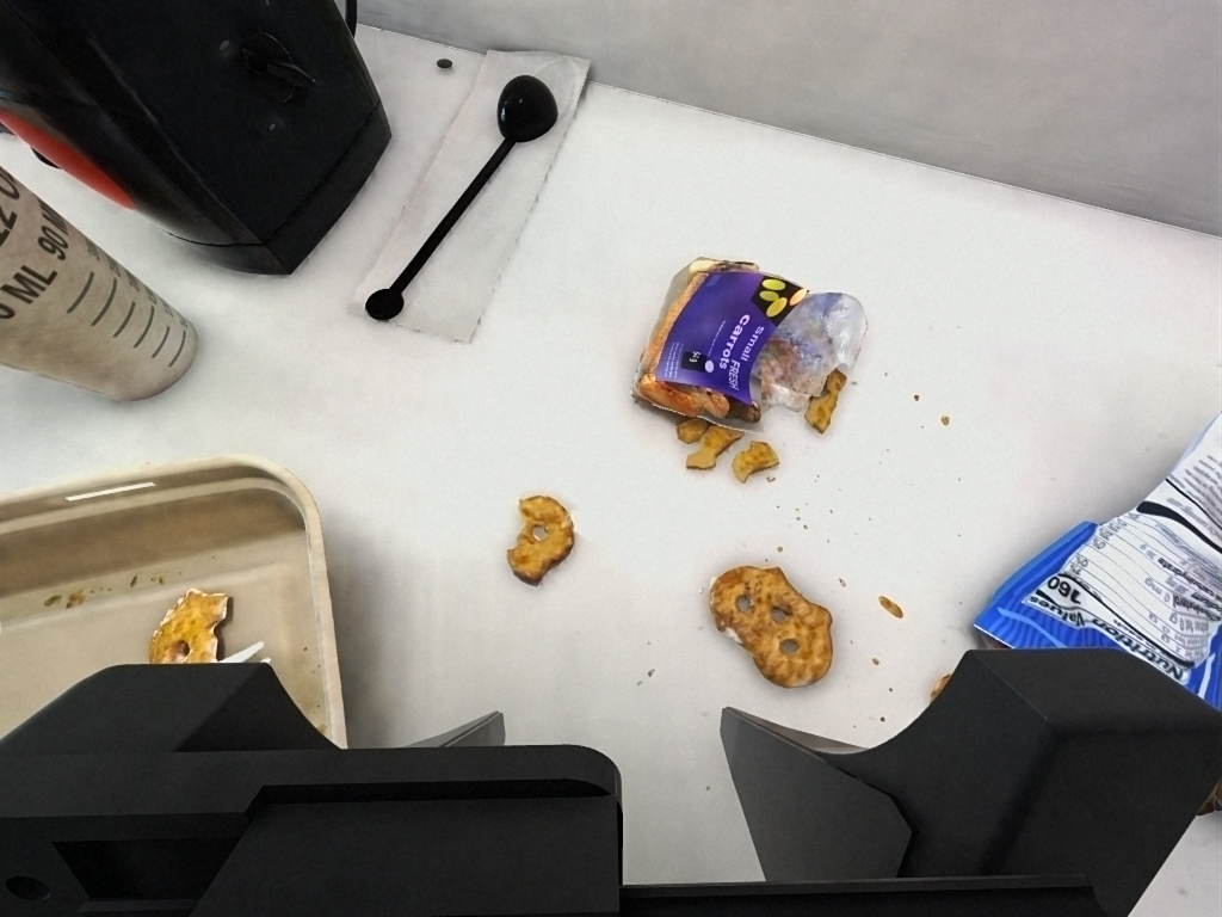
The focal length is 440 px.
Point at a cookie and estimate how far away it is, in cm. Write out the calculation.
Location: (781, 669)
Edges: (746, 650), (802, 596)
Size in pixels = √((802 − 746)² + (650 − 596)²) = 78 px
Physical size ≈ 3.7 cm
Distance = focal length × physical size ÷ size in pixels = 440 × 3.7 ÷ 78 = 20.9 cm
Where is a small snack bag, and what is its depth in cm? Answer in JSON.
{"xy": [729, 344], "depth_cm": 20.8}
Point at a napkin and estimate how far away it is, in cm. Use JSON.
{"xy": [452, 272], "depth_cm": 27.4}
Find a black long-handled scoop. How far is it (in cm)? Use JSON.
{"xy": [519, 114], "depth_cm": 29.5}
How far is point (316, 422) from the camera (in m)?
0.245
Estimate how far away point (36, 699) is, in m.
0.190
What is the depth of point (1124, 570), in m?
0.194
